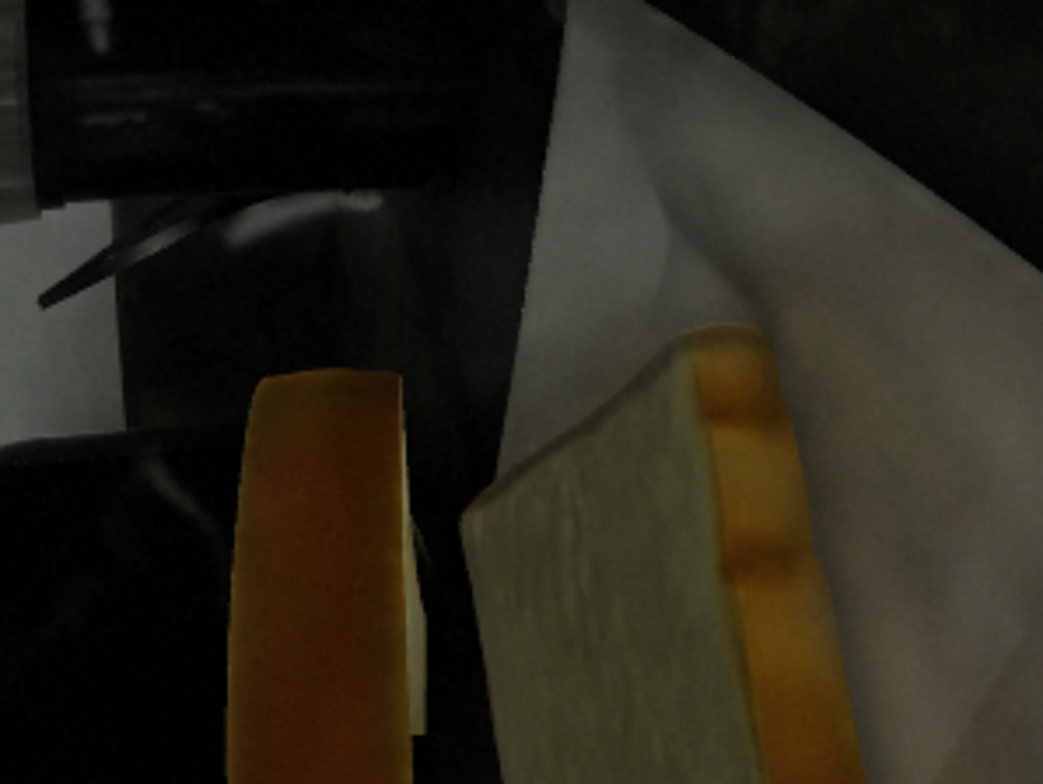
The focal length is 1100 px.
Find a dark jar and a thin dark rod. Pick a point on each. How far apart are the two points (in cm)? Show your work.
Dark jar: pixel (302, 26), depth ~ 31.0 cm
Thin dark rod: pixel (106, 267), depth ~ 35.3 cm
Difference across the image ~ 9.6 cm
Depth difference = 35.3 - 31.0 = 4.3 cm
Distance = sqrt(difference across the image**2 + depth difference**2) = sqrt(9.6**2 + 4.3**2) = 10.5 cm
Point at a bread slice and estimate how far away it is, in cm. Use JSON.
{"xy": [316, 523], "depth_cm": 12.8}
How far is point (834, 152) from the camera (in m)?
0.14
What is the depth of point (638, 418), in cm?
18.4
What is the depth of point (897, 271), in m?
0.13
